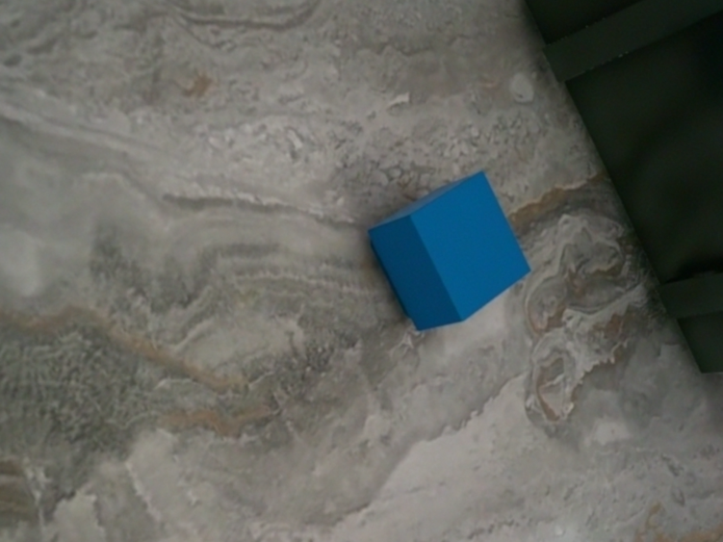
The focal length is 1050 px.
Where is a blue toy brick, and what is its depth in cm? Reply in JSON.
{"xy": [443, 236], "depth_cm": 27.7}
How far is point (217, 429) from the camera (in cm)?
25.2
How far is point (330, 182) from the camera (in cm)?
28.8
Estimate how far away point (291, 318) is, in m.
0.27
